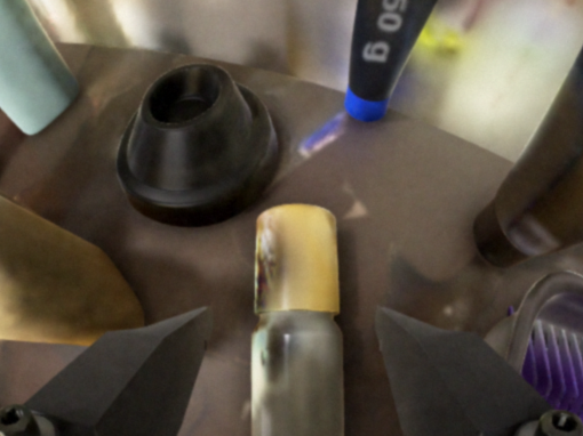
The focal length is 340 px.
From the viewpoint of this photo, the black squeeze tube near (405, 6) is 107 mm away.
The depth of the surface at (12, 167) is 168 mm.
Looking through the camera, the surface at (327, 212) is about 120 mm away.
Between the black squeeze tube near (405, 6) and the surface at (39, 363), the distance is 226 mm.
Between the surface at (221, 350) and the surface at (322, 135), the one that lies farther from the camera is the surface at (322, 135).
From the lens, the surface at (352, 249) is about 143 mm away.
